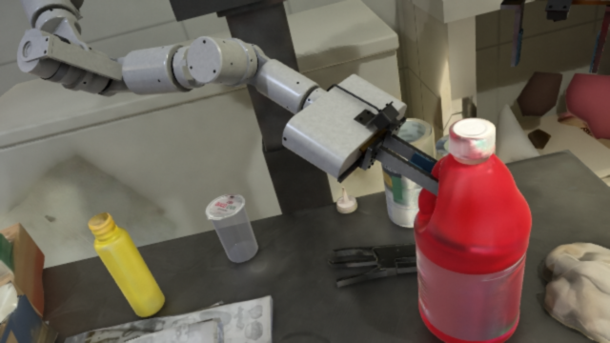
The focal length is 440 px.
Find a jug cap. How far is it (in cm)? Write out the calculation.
Location: (470, 133)
Opposite edges: (449, 139), (495, 139)
Span in pixels = 495 − 449 = 46 px
Real span ≈ 4.6 cm
Depth = focal length × real span ÷ span in pixels = 440 × 4.6 ÷ 46 = 44.0 cm
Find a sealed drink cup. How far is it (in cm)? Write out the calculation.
Location: (233, 226)
Opposite edges: (221, 196), (240, 261)
Span in pixels = √((240 − 221)² + (261 − 196)²) = 68 px
Real span ≈ 13.0 cm
Depth = focal length × real span ÷ span in pixels = 440 × 13.0 ÷ 68 = 84.1 cm
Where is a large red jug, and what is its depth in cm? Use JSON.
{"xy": [484, 266], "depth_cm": 49.3}
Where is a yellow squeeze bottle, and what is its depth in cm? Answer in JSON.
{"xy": [129, 281], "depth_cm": 73.2}
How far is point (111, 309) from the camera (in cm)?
81.9
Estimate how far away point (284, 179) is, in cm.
110.5
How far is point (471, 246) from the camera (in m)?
0.482
